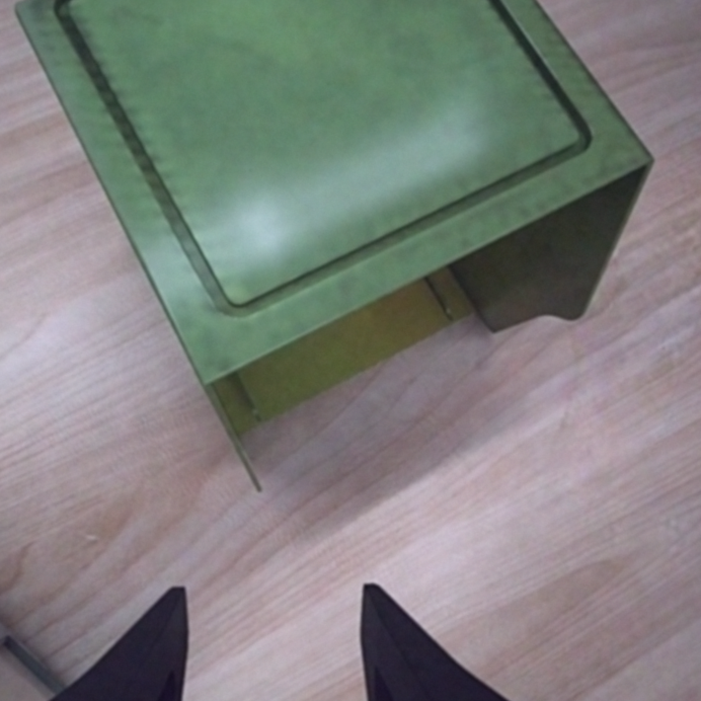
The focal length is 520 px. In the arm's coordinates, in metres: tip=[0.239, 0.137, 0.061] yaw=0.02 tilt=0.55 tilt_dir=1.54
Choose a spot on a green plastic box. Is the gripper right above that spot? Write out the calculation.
Green plastic box: pixel (442, 129)
Going straight down, the gripper lands at: (266, 541)
Error right in the image ≈ 0.047 m
Error up in the image ≈ 0.120 m
Image right, in the arm's axes = (cos(yaw), sin(yaw)) = (cos(0.02), sin(0.02)) = (1.000, 0.020)
Image up, in the arm's axes = (-sin(yaw), cos(yaw)) = (-0.020, 1.000)
Move = error right * image right + error up * image up = 0.047 * (1.000, 0.020) + 0.120 * (-0.020, 1.000) = (0.045, 0.121) m
New position = tip + move = (0.239, 0.137) + (0.045, 0.121) = (0.284, 0.258) m
Distance to move = sqrt(0.045^2 + 0.121^2) = 0.129 m
Lined up (within 0.02 m)? 0.129 >= 0.02, so no
